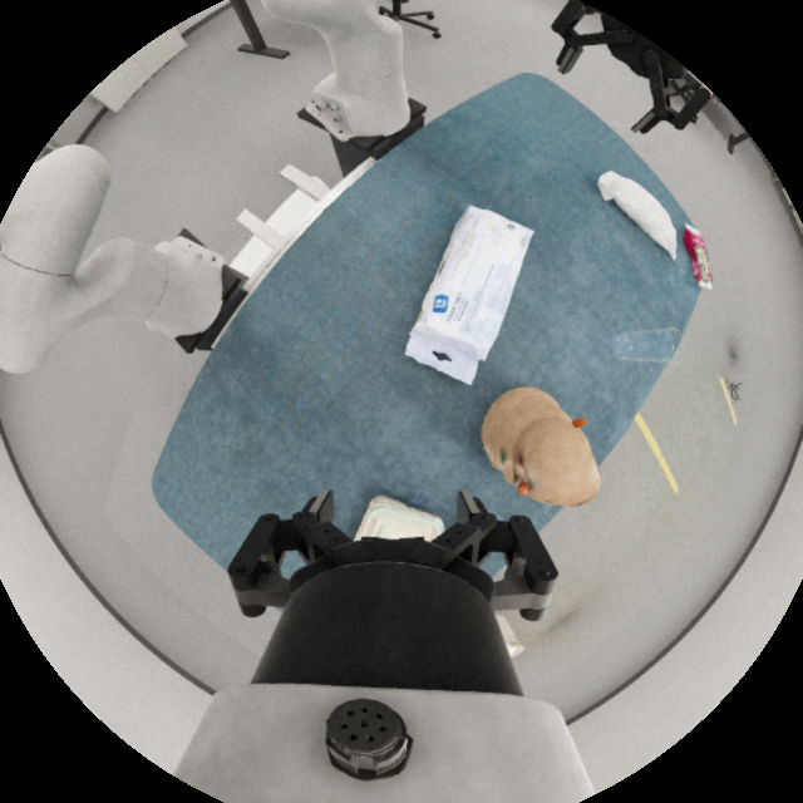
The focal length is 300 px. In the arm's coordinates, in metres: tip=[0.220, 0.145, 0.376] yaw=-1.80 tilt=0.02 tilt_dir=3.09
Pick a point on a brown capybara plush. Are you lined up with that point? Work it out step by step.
Brown capybara plush: at (531, 449)
Where the gripper would land: (398, 420)
Error right in the image: about 0.141 m
Error up in the image: about 0.007 m (as if seen from straight overhead; perspective puts the point's pixel below the landing spot)
Image right, in the arm's axes = (cos(yaw), sin(yaw)) = (cos(-1.80), sin(-1.80)) = (-0.227, -0.974)
Image up, in the arm's axes = (-sin(yaw), cos(yaw)) = (0.974, -0.227)
Move = error right * image right + error up * image up = 0.141 * (-0.227, -0.974) + 0.007 * (0.974, -0.227) = (-0.025, -0.139) m
New position = tip + move = (0.220, 0.145) + (-0.025, -0.139) = (0.195, 0.006) m
Length of the move = sqrt((-0.025)^2 + (-0.139)^2) = 0.141 m
Lined up (within 0.02 m)? 0.141 >= 0.02, so no
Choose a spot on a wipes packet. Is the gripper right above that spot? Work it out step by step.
Wipes packet: at (482, 249)
Where the gripper would land: (398, 420)
Error right in the image: about 0.114 m
Error up in the image: about 0.249 m
Image right, in the arm's axes = (cos(yaw), sin(yaw)) = (cos(-1.80), sin(-1.80)) = (-0.227, -0.974)
Image up, in the arm's axes = (-sin(yaw), cos(yaw)) = (0.974, -0.227)
Move = error right * image right + error up * image up = 0.114 * (-0.227, -0.974) + 0.249 * (0.974, -0.227) = (0.217, -0.168) m
New position = tip + move = (0.220, 0.145) + (0.217, -0.168) = (0.437, -0.023) m
Length of the move = sqrt(0.217^2 + (-0.168)^2) = 0.274 m
Lined up (within 0.02 m)? 0.274 >= 0.02, so no
